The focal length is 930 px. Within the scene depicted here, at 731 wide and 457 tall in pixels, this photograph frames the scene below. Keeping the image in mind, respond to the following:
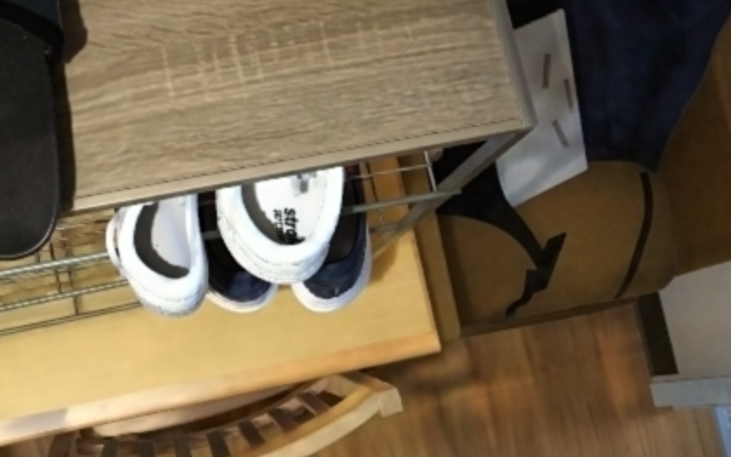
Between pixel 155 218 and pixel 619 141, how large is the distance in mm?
1087

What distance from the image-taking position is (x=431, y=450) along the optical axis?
2067mm

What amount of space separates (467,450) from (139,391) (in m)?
1.046

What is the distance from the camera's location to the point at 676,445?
2.194 meters

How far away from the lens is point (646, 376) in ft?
7.263

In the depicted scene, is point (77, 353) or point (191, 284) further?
point (77, 353)

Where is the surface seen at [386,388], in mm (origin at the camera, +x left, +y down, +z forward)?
(-27, 209, 1210)

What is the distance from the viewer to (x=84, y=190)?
644 millimetres

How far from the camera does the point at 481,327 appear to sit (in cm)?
187.1

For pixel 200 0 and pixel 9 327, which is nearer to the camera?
pixel 200 0

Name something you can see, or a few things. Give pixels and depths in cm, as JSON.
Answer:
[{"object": "shoe rack", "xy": [141, 84], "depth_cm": 66.8}, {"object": "white sneaker", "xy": [158, 280], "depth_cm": 76.0}]

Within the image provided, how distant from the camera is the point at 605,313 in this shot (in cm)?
222.4

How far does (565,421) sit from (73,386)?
4.210ft

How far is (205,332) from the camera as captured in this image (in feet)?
4.149

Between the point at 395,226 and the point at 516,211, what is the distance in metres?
0.654

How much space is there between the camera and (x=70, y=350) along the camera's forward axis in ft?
4.010

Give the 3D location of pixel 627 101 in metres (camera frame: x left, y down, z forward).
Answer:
(-0.452, -0.219, 1.614)
